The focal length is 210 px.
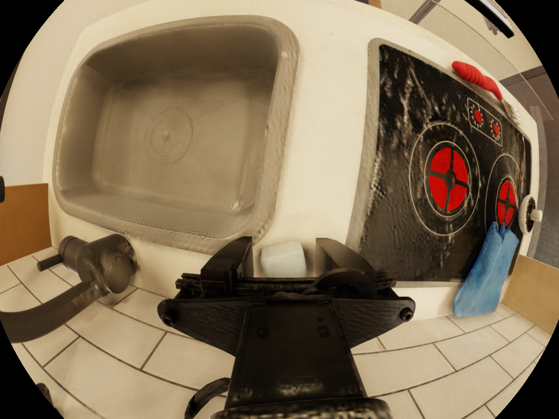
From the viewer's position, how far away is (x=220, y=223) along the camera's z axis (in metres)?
0.16

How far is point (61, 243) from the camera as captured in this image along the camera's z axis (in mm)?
99

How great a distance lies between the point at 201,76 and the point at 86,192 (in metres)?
0.18

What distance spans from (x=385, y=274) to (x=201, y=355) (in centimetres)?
11.0

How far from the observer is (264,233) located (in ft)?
0.42

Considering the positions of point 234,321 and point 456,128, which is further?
point 456,128

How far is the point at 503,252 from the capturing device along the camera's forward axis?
0.412 ft

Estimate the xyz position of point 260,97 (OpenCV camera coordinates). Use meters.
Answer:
(-0.019, -0.110, 0.181)

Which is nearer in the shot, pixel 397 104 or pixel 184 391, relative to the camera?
pixel 184 391

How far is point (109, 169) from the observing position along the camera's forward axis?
0.621 ft

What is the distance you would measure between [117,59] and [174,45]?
0.08m

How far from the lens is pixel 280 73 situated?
0.11 meters

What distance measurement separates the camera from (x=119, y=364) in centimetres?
6.4

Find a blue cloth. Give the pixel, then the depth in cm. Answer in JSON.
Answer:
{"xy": [492, 273], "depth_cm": 12.8}

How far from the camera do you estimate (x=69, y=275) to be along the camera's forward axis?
112 millimetres

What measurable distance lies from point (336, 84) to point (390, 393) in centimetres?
19.6

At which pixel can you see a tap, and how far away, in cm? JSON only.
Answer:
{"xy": [57, 260], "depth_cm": 9.0}

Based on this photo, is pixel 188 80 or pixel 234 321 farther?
pixel 188 80

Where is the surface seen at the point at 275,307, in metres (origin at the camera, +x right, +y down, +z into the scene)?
(-0.001, 0.030, 0.059)
